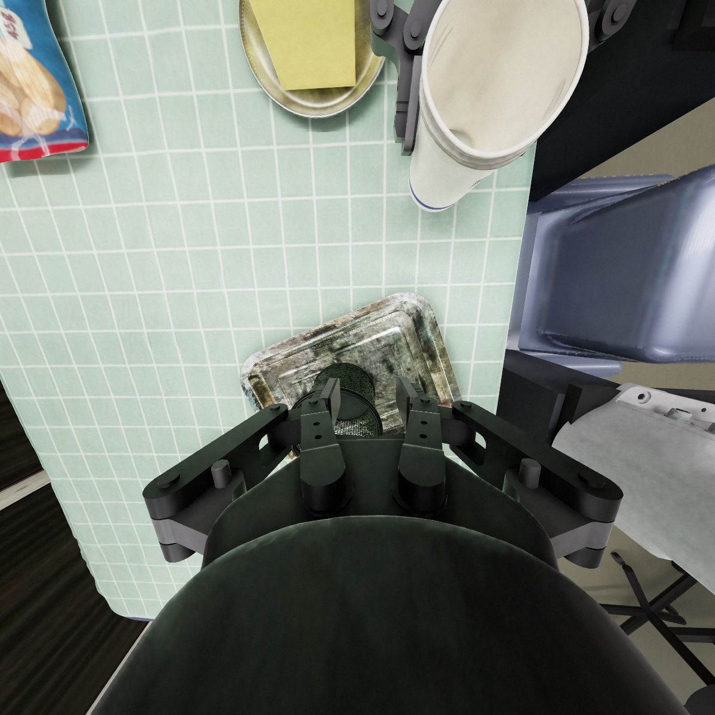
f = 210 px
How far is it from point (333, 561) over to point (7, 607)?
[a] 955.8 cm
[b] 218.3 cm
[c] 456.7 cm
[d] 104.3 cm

[d] 104.3 cm

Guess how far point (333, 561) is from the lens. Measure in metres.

0.022 m.

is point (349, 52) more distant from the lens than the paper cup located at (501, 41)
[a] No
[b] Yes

[b] Yes

